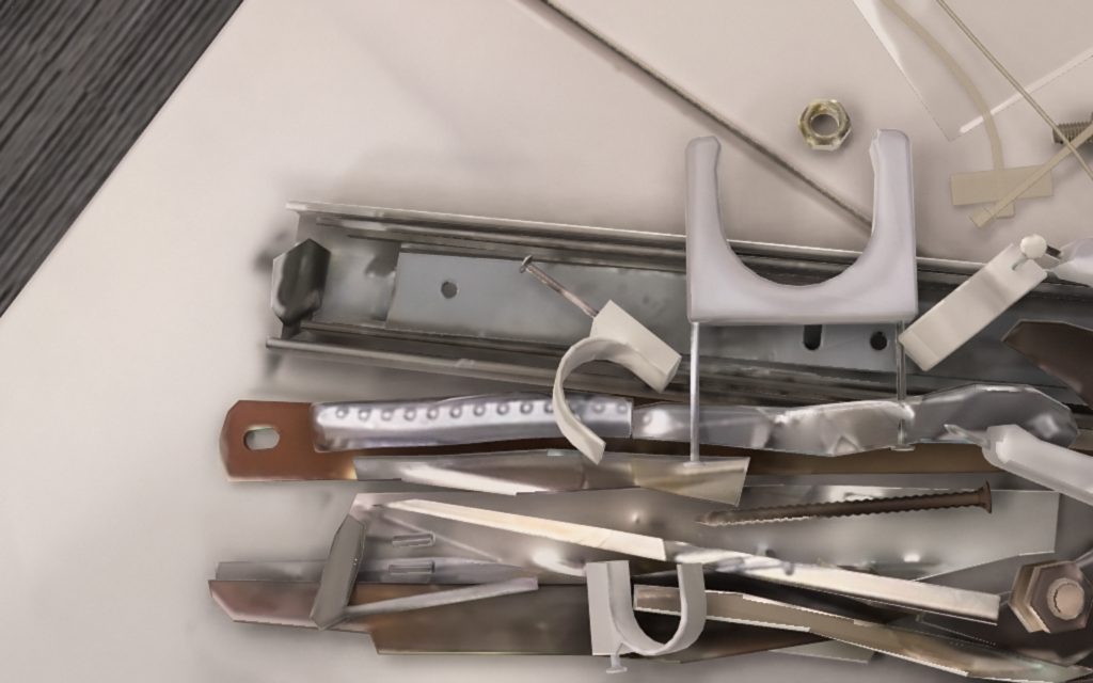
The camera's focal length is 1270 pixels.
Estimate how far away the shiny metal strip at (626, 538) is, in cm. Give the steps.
True size ≈ 15.2 cm
Opposite edges: (417, 499), (999, 610)
Size in pixels = sqrt((999 - 417)^2 + (610 - 499)^2) = 592 px
Distance from the camera = focal length * true size / size in pixels = 1270 * 15.2 / 592 = 32.6 cm
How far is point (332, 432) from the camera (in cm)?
34.2
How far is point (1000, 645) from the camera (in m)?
0.312
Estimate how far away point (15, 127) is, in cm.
125.5
